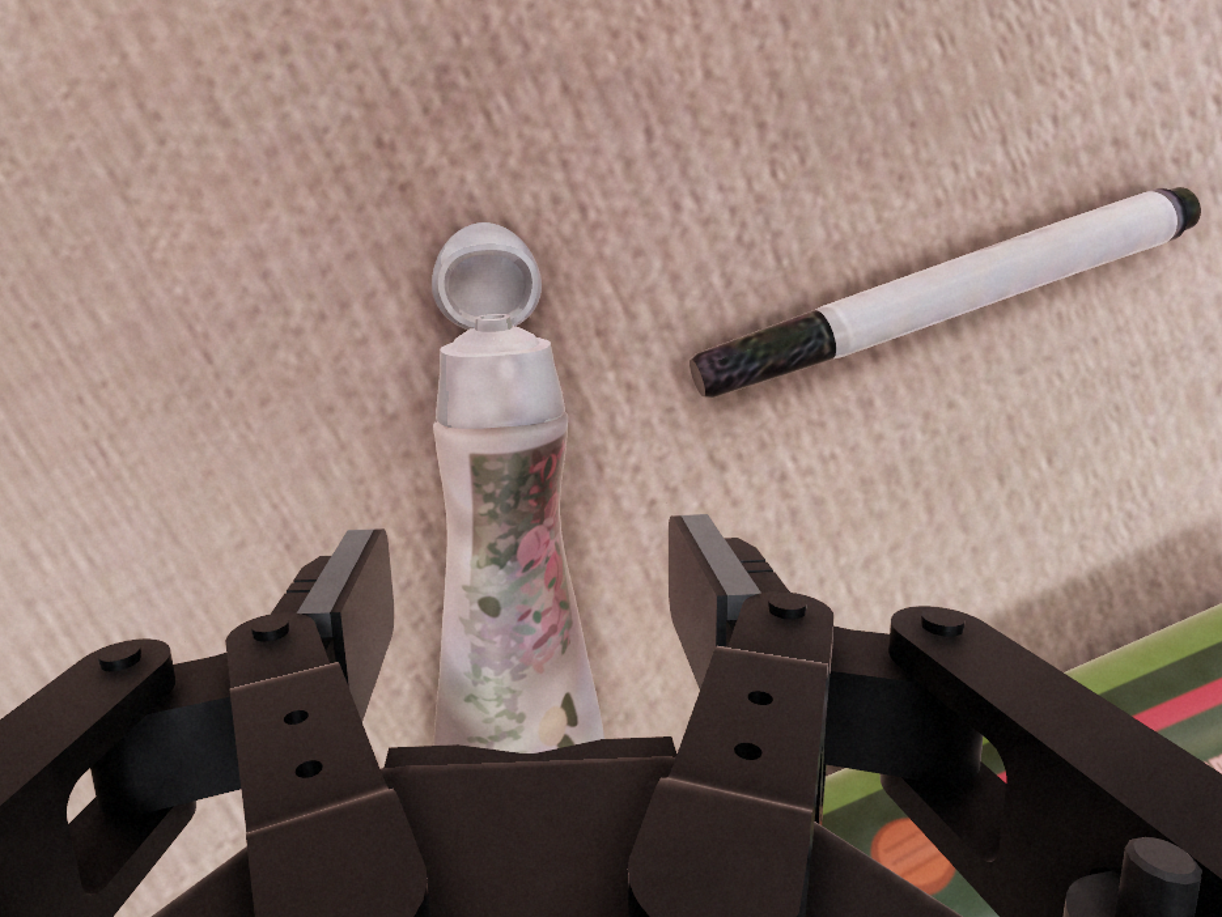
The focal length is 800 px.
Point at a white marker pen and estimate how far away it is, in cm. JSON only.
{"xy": [1040, 264], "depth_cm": 21.8}
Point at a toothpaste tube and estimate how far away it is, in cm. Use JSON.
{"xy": [506, 667], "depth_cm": 20.6}
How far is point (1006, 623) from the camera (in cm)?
24.9
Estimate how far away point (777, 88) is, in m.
0.224
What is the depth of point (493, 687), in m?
0.209
